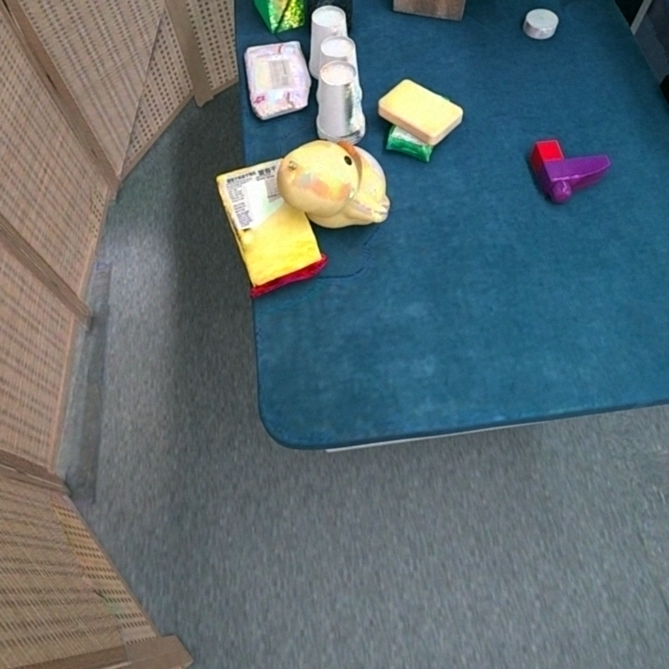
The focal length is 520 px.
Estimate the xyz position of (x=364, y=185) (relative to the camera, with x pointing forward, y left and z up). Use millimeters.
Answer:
(687, -39, 196)

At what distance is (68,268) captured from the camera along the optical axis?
4.775ft

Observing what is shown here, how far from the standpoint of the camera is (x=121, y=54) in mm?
1553

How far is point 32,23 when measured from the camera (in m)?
1.288

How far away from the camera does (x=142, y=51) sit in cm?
161.1

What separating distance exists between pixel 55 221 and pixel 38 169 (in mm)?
137

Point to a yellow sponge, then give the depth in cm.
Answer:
[437, 115], 78.2 cm

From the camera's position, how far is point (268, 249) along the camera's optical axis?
68.7cm

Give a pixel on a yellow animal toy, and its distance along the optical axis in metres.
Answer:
(340, 191), 0.641 metres

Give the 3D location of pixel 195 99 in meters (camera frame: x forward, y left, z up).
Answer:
(1.934, 0.515, 0.872)

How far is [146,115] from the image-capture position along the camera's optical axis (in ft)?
5.730

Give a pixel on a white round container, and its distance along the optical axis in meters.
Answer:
[542, 29], 0.917 meters

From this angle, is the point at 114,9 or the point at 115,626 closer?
the point at 115,626

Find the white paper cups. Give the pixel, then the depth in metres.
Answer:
(339, 81), 0.757 metres

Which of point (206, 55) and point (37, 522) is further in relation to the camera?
point (206, 55)

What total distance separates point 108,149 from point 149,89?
9.58 inches

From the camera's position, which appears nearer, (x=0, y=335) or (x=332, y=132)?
(x=332, y=132)

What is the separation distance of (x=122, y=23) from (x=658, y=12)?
4.477 ft

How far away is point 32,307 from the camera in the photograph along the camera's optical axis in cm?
127.7

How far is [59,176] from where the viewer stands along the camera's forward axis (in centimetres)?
142.5

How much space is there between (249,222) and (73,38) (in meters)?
1.113
